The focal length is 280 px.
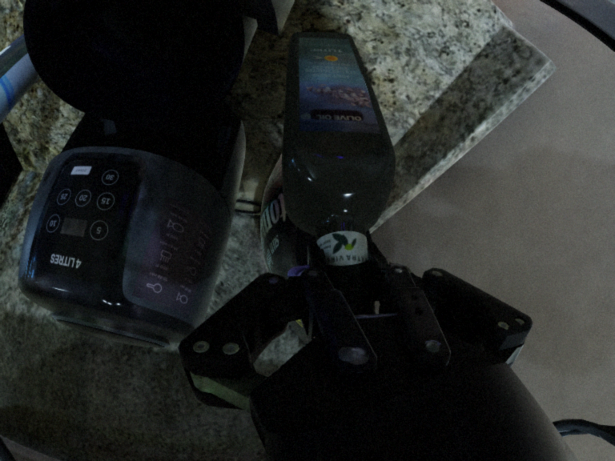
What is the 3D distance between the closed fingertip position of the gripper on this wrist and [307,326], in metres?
0.06

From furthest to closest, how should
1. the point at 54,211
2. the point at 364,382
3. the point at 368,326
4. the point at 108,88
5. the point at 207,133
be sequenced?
the point at 207,133, the point at 108,88, the point at 54,211, the point at 368,326, the point at 364,382

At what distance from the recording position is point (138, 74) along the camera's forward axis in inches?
9.70

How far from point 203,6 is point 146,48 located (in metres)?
0.10

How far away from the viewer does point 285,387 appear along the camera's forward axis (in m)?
0.07

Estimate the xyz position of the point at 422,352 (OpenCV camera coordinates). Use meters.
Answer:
(0.033, 0.036, 0.071)

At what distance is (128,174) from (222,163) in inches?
4.82

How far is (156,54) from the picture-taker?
0.27 meters

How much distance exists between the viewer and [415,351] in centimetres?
7.3

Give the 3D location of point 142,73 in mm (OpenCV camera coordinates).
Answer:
(-194, -185, 249)

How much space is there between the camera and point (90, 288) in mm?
166

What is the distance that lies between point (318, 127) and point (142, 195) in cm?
16.1

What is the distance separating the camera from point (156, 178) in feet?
0.73

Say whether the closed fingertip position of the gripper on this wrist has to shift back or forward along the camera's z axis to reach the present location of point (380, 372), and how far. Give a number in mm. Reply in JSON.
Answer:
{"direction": "back", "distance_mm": 101}

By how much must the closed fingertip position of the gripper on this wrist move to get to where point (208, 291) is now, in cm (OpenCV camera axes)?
(-13.1, 5.3, 12.0)

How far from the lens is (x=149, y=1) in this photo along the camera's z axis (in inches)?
7.70

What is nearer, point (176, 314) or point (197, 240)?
point (176, 314)

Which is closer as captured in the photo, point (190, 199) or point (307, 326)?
point (307, 326)

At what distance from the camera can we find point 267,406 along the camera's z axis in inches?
2.39

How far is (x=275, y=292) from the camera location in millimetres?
112

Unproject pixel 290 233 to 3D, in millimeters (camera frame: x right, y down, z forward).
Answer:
(-22, 4, 353)

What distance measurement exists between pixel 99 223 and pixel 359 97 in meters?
0.23

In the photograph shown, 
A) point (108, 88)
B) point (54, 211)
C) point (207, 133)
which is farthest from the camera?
point (207, 133)

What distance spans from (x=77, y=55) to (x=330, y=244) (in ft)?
1.07

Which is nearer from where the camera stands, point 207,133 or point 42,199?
point 42,199

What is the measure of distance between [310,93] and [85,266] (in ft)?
0.72

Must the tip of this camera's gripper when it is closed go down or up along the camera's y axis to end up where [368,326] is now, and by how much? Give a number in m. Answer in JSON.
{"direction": "down", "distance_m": 0.018}
